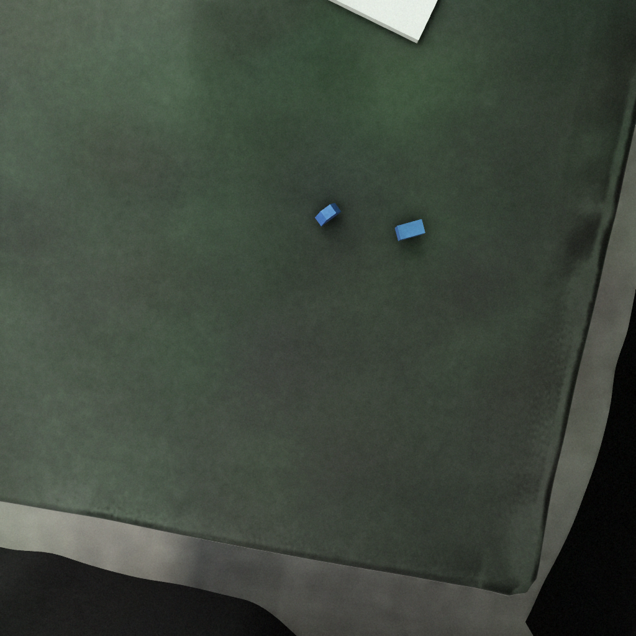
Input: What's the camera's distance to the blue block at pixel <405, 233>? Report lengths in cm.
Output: It's about 44.4 cm away.
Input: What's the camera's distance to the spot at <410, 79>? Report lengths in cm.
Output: It's about 46.4 cm away.
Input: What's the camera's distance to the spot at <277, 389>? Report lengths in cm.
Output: It's about 47.9 cm away.
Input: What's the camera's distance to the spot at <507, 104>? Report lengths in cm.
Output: It's about 46.5 cm away.
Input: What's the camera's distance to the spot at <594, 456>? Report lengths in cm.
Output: It's about 123.7 cm away.
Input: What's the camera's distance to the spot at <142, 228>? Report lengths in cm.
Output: It's about 47.1 cm away.
